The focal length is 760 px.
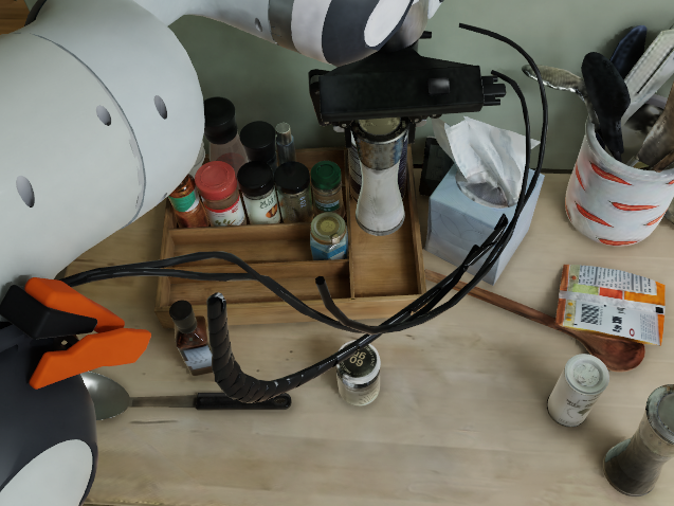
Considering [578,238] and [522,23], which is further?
[578,238]

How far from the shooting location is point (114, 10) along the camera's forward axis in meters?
0.392

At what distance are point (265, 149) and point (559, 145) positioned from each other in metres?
0.433

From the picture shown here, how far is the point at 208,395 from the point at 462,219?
39.7cm

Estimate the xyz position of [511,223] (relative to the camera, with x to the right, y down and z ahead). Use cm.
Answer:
(15.7, -2.6, 68.4)

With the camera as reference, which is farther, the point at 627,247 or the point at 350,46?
the point at 627,247

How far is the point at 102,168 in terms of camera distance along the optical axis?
34.6 cm

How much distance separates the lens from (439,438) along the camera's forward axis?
0.952m

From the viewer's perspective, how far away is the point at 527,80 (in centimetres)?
101.7

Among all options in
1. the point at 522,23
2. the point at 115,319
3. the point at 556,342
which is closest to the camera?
the point at 115,319

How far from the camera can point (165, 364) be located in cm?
102.2

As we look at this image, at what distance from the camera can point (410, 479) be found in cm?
92.8

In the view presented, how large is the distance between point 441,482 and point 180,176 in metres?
0.643

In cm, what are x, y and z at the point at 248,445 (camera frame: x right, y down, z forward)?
(-11.1, 24.0, 95.9)

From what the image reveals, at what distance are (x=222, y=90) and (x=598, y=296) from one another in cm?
58.9

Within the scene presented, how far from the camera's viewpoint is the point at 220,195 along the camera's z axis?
1.019 m

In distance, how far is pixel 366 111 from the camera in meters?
0.646
